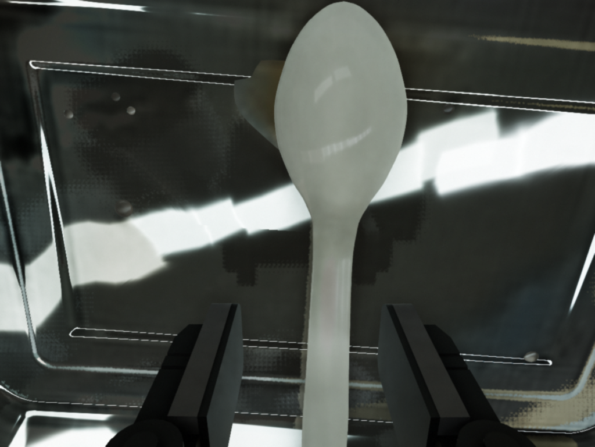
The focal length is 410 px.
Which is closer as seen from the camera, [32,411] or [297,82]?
[297,82]

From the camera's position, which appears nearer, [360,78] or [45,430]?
[360,78]

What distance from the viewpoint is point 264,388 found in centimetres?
13.9

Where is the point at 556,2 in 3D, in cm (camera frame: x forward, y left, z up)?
(9.6, -6.2, 5.2)

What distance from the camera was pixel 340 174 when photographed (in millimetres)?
95

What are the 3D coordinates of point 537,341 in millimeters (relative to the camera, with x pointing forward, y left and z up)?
(131, -78, -38)

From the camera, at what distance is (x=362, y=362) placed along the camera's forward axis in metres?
0.13

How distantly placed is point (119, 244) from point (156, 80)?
4.8cm

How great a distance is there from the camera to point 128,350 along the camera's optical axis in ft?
0.43

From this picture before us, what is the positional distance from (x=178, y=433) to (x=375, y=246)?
75 mm

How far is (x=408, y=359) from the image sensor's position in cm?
8.1

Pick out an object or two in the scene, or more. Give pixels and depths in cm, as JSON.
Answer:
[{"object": "white spoon", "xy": [325, 127], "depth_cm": 9.1}]

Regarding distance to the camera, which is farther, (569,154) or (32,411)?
(32,411)

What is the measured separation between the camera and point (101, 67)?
10.1 centimetres

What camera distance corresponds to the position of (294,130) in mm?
94

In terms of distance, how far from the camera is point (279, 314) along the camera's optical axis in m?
0.13

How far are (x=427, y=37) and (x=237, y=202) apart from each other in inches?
2.54

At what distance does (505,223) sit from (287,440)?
0.10 m
